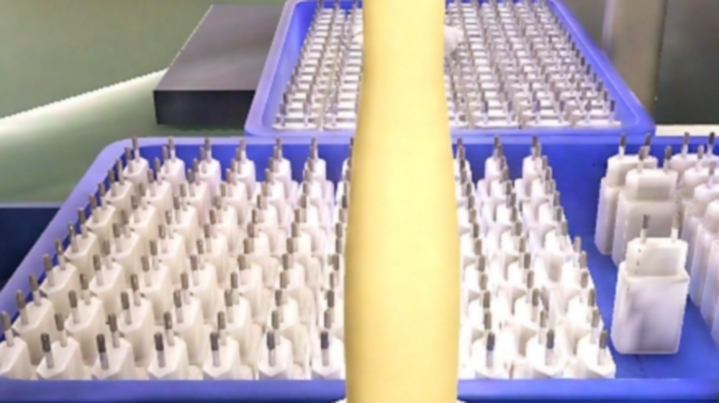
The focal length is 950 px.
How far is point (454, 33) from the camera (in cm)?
88.9
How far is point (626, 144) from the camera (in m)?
0.712
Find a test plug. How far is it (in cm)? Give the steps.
Location: (393, 390)
Endpoints: (347, 222), (458, 222)
Size in the image = 458 − 347 = 111 px
True size ≈ 1.2 cm
Distance from the camera = focal length × true size ÷ size in the image = 950 × 1.2 ÷ 111 = 10.3 cm
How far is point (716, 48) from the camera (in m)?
1.221
